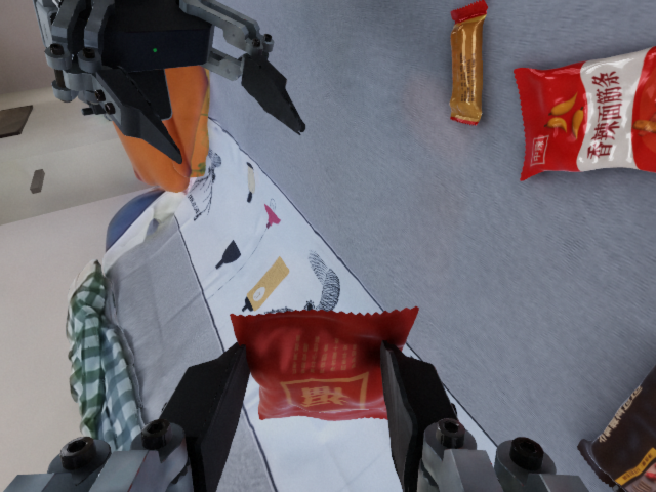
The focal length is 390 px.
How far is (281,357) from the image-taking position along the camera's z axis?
12.3 cm

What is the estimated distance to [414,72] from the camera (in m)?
0.305

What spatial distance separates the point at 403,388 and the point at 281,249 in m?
0.699

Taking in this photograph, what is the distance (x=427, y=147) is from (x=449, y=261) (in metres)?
0.101

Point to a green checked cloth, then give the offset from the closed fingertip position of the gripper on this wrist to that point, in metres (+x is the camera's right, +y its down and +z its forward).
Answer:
(108, 398), offset (-0.438, 0.273, 0.635)

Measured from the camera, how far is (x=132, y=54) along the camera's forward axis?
22.0 centimetres

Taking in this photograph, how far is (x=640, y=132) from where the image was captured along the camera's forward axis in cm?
17.3

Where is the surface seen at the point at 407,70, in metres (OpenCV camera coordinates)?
(0.064, -0.142, 0.312)

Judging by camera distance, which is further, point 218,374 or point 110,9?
point 110,9

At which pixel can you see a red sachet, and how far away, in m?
(322, 357), 0.123 m

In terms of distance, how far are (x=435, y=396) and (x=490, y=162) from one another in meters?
0.213

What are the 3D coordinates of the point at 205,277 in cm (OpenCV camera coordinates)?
(-28.5, 7.3, 90.0)

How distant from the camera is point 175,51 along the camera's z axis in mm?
236

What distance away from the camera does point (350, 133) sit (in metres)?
0.432

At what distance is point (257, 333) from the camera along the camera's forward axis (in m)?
0.121

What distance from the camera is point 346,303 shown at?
59.6 centimetres

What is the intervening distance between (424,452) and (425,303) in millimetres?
331

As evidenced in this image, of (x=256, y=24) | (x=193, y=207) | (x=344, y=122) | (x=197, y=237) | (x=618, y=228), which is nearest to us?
(x=618, y=228)

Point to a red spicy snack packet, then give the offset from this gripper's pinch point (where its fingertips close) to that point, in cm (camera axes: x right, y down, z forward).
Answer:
[573,115], offset (13.0, -9.9, 5.4)

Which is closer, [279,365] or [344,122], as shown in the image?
[279,365]
